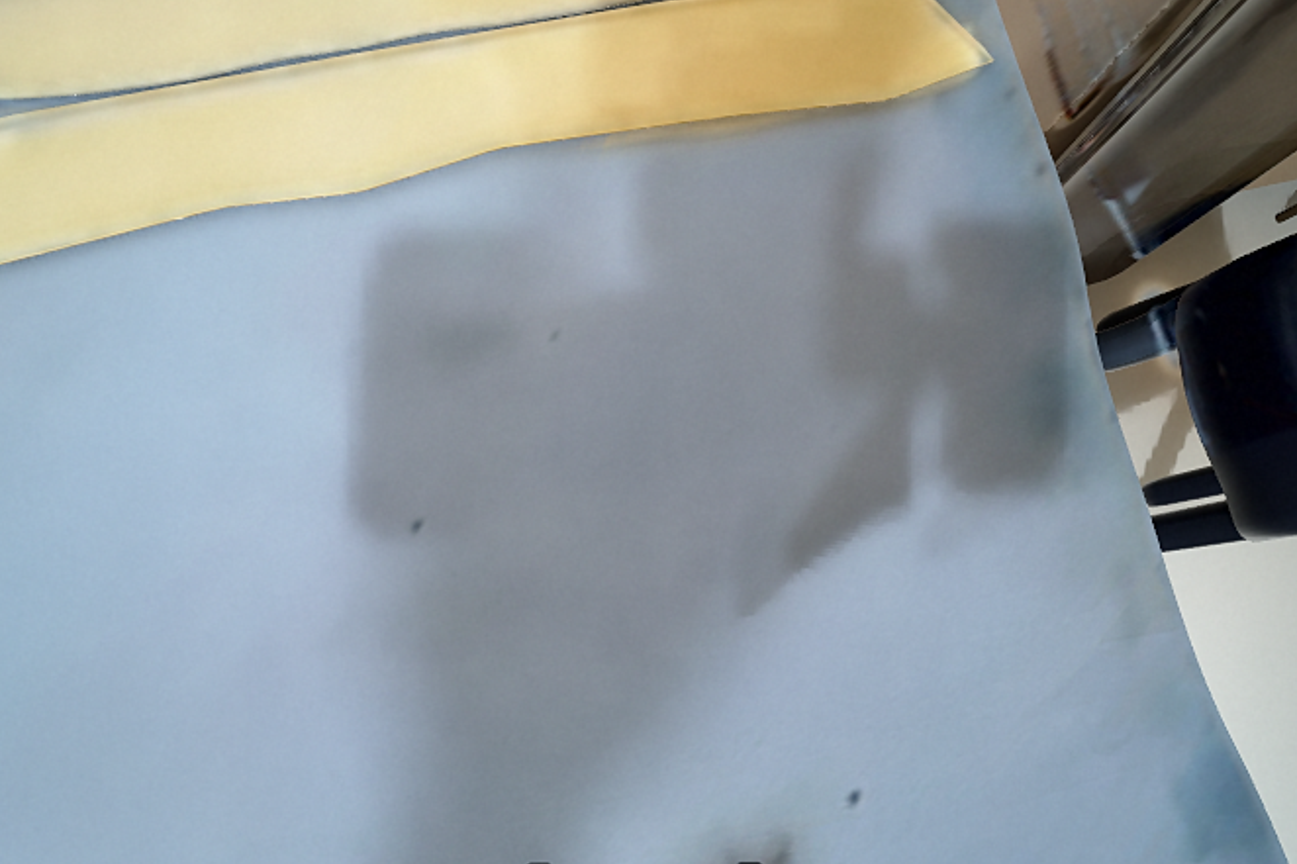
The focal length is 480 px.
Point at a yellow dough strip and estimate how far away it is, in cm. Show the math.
Position in the image: (510, 75)
Opposite edges: (419, 43), (443, 166)
Size in pixels = sqrt((443 - 419)**2 + (166 - 43)**2) = 125 px
Actual size ~ 3.7 cm
Depth = focal length * actual size / size in pixels = 480 * 3.7 / 125 = 14.2 cm
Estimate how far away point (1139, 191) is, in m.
0.712
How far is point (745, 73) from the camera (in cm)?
14.5
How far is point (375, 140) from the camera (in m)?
0.133
